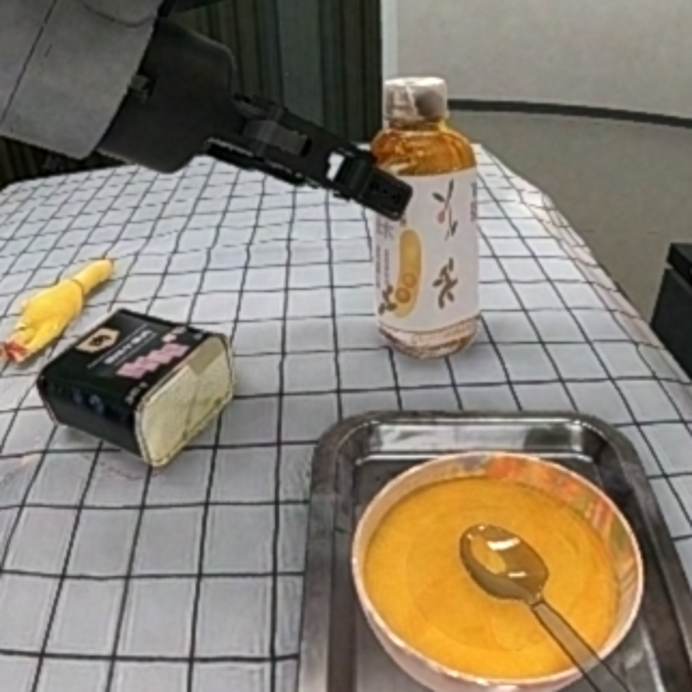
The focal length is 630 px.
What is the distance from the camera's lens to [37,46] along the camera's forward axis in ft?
0.716

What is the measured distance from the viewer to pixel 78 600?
0.900ft

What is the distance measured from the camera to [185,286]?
0.537 m

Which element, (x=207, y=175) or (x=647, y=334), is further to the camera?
(x=207, y=175)

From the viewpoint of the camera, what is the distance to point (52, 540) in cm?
30.3

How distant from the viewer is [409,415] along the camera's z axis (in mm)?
361

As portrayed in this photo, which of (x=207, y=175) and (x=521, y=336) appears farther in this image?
(x=207, y=175)

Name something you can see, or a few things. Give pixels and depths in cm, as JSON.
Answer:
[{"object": "clear grey spoon", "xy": [527, 564], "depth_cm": 23.5}]

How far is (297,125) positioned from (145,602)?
0.769 ft

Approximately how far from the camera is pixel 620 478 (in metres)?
0.320

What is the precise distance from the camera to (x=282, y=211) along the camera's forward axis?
0.670 metres

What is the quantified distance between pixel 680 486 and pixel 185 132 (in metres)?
0.329

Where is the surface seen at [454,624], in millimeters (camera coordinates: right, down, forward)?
(42, 105, 218)

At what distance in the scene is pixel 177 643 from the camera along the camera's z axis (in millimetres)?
256

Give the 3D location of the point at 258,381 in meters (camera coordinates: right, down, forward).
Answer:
(-0.059, 0.024, 0.419)

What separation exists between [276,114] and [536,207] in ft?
1.588

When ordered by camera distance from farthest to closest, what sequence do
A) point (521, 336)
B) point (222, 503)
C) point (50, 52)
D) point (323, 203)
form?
point (323, 203) > point (521, 336) > point (222, 503) > point (50, 52)

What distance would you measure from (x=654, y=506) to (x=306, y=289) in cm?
32.8
